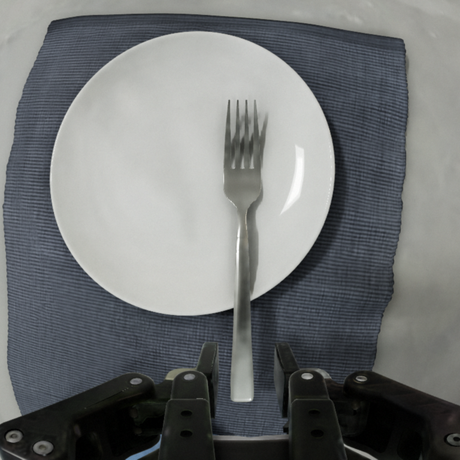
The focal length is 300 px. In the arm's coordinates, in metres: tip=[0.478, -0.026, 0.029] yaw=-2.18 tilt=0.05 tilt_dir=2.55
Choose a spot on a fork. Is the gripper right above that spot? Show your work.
Fork: at (250, 188)
Where the gripper would land: (245, 331)
Gap right in the image: about 0.003 m
Gap up in the image: about 0.091 m
Image right, in the arm's axes = (cos(yaw), sin(yaw)) = (cos(-2.18), sin(-2.18)) = (-0.572, -0.820)
Image up, in the arm's axes = (-sin(yaw), cos(yaw)) = (0.820, -0.572)
Move = gap right * image right + gap up * image up = 0.003 * (-0.572, -0.820) + 0.091 * (0.820, -0.572) = (0.073, -0.055) m
New position = tip + move = (0.478, -0.026) + (0.073, -0.055) = (0.551, -0.081) m
Length of the move = sqrt(0.073^2 + (-0.055)^2) = 0.091 m
Lined up (within 0.02 m)? 0.091 >= 0.02, so no
